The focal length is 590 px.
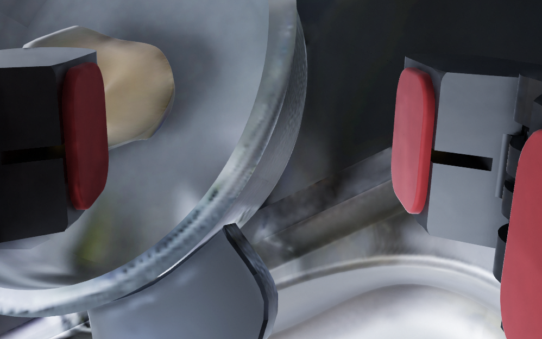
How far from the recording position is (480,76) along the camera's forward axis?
0.123 meters

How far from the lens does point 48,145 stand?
0.422ft

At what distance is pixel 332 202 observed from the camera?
23.6cm

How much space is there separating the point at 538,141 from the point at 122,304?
0.153 metres

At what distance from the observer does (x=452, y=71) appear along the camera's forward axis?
5.00 inches

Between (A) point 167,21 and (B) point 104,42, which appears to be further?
(A) point 167,21

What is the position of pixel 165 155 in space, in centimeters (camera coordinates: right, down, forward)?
(-4.8, -0.6, 26.5)

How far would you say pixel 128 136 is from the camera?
0.247m

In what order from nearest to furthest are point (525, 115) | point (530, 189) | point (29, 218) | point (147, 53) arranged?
point (530, 189), point (525, 115), point (29, 218), point (147, 53)

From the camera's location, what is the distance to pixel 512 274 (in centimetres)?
8.9

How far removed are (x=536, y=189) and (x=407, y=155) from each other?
0.066 m

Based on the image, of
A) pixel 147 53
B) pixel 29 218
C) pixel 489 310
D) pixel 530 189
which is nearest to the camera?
pixel 530 189

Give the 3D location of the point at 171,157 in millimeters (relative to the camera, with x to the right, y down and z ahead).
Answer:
(-45, -5, 264)

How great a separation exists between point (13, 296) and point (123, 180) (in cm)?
8.1

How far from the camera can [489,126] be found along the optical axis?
125mm

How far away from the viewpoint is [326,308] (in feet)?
1.236

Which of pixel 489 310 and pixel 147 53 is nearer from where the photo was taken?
pixel 147 53

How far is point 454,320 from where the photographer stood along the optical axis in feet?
1.233

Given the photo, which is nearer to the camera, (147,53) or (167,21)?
(147,53)

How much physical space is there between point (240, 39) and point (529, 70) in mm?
153

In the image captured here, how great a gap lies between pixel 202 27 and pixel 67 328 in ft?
0.493

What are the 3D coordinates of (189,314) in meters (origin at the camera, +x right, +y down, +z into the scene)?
(-0.026, 0.047, 0.190)

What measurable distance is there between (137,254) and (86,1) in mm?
131
